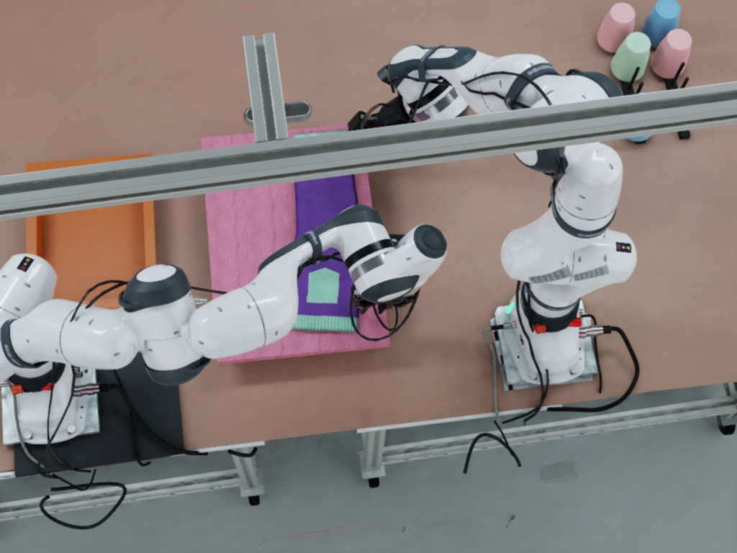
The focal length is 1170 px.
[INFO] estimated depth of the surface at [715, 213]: 2.7 meters.
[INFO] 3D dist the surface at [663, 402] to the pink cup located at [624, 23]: 1.1 meters.
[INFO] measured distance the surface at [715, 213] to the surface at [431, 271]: 0.9 meters.
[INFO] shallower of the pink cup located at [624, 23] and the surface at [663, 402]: The pink cup located at [624, 23].
